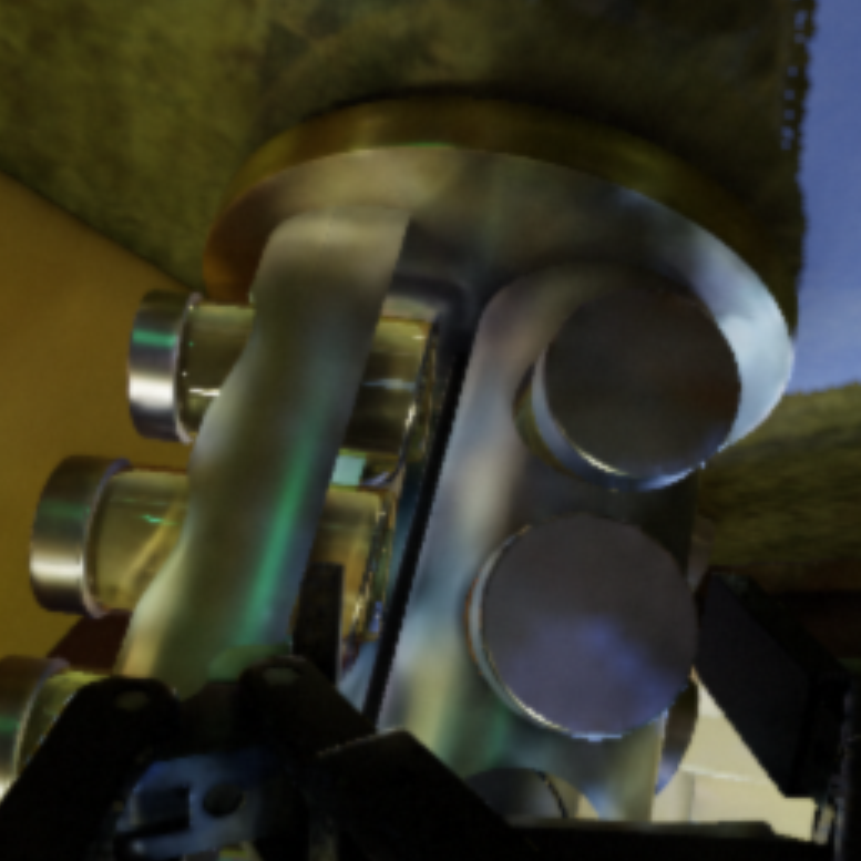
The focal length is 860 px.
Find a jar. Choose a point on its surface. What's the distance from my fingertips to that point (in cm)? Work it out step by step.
Where the fingertips would meet: pixel (513, 599), depth ≈ 16.8 cm
Jar: pixel (121, 543), depth ≈ 21.5 cm
Ahead = object depth − fingertip depth = 21.5 − 16.8 = 4.7 cm
Right of the fingertips ≈ -8.9 cm
Down from the fingertips ≈ -0.8 cm
Total distance = √(ahead² + right² + down²) = √(4.7² + (-8.9)² + (-0.8)²) = 10.1 cm
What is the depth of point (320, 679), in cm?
11.3
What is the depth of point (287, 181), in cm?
23.2
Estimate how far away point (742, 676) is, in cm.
14.4
